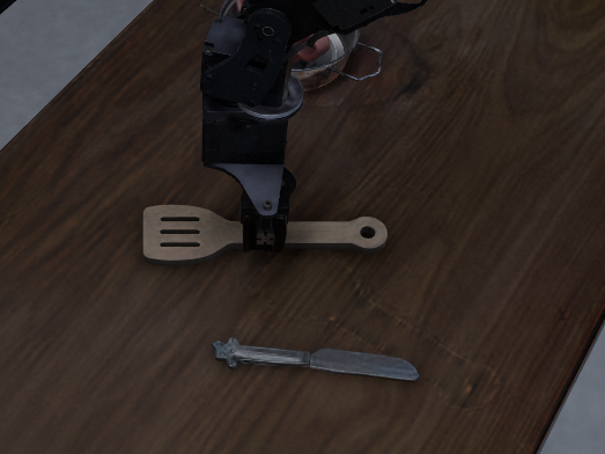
Range to the grey knife seen at (355, 367)? about 73.0 cm
Range to the spot at pixel (538, 240)? about 80.5 cm
Range to the wooden slotted spatula seen at (189, 239)? about 77.6 cm
Range to the spot at pixel (242, 253)? about 78.3 cm
Range to the spot at pixel (134, 410)? about 70.5 cm
